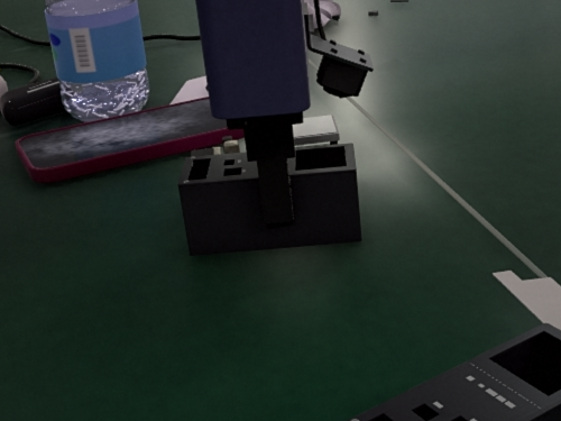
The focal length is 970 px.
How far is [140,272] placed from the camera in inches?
20.96

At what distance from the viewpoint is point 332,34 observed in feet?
3.075

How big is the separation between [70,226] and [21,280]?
6.6cm

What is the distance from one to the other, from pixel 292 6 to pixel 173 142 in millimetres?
270

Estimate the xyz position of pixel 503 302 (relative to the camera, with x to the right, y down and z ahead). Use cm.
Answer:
(10.8, 4.4, 46.3)

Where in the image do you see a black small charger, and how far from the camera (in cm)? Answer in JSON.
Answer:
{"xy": [27, 101], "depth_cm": 77.2}

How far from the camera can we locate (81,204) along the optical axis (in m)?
0.625

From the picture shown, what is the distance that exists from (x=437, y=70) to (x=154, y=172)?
0.273 metres

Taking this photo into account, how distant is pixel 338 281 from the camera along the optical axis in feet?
1.638

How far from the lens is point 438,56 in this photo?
83.7 centimetres

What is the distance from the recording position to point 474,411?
320mm

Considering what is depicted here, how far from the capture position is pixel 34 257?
0.563m

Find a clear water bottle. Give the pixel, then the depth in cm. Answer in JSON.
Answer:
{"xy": [77, 11], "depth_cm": 72.5}

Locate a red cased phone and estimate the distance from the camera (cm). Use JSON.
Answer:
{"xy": [145, 126], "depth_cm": 71.9}

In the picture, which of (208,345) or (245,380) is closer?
(245,380)

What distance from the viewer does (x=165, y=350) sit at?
18.01 inches

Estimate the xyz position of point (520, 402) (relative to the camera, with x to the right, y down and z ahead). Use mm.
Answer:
(81, 65, 321)

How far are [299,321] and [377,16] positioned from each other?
1.901 ft

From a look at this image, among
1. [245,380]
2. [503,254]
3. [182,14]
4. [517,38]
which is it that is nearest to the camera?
[245,380]

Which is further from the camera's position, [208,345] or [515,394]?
[208,345]
